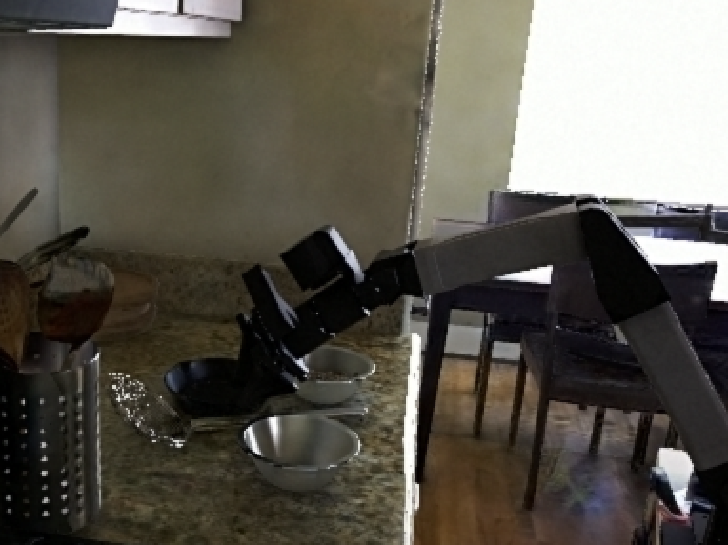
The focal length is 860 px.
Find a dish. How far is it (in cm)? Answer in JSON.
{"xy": [315, 452], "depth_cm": 103.6}
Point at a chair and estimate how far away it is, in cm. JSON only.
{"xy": [587, 382], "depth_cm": 259.6}
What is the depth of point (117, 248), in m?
1.56
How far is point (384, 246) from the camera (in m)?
1.46
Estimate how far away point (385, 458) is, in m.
1.06
